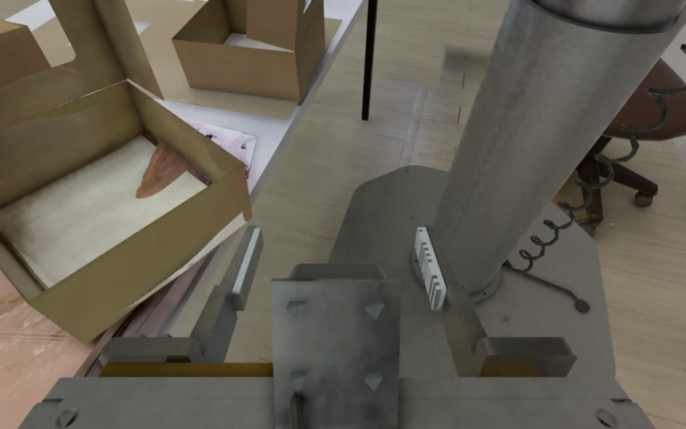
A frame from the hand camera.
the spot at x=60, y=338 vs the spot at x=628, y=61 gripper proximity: The spot at x=60, y=338.
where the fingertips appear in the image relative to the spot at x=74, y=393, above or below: Above.
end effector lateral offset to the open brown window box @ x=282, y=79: Left by 7.7 cm.
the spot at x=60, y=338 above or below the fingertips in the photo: Below.
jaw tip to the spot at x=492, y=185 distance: 37.6 cm.
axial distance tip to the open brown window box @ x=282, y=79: 33.4 cm.
